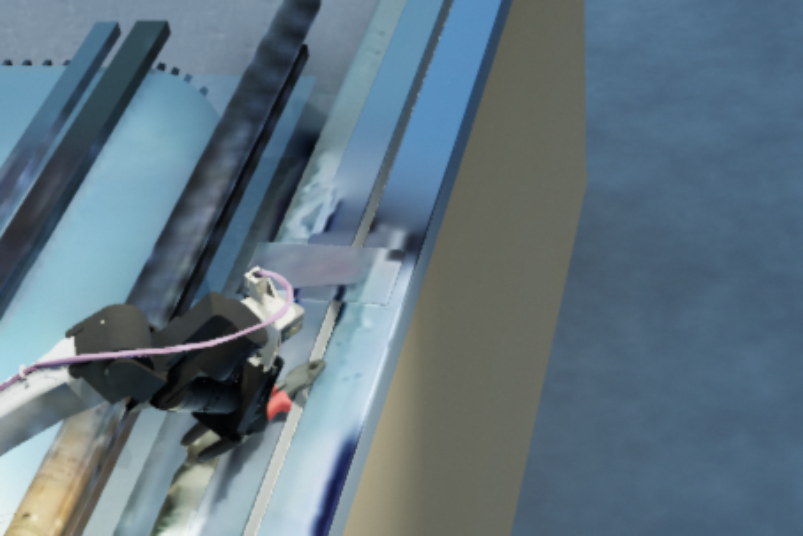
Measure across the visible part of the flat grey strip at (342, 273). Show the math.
Physical size ~ 19.5 cm
Edges: (247, 267), (397, 277)
Apparent size = sqrt((397 - 247)**2 + (277 - 267)**2) = 150 px
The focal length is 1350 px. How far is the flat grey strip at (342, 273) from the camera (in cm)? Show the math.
Depth = focal length * physical size / apparent size = 1350 * 19.5 / 150 = 175.5 cm
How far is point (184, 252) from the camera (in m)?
2.23
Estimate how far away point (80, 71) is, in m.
2.80
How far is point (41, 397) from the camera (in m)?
1.29
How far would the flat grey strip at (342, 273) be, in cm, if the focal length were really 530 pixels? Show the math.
Depth = focal length * physical size / apparent size = 530 * 19.5 / 150 = 68.9 cm
